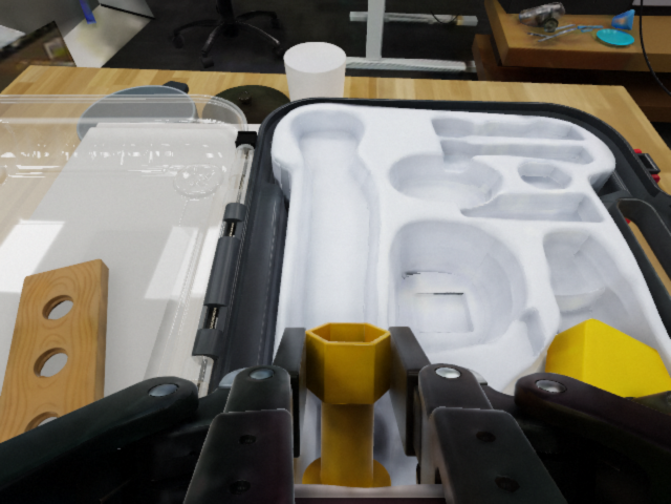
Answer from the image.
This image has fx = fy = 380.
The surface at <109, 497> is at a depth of 0.069 metres.
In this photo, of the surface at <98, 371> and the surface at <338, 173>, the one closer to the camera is the surface at <98, 371>.
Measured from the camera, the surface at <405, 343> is 0.108 metres away.
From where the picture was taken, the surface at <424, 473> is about 0.070 metres away.
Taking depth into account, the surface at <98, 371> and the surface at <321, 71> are 0.372 metres apart.
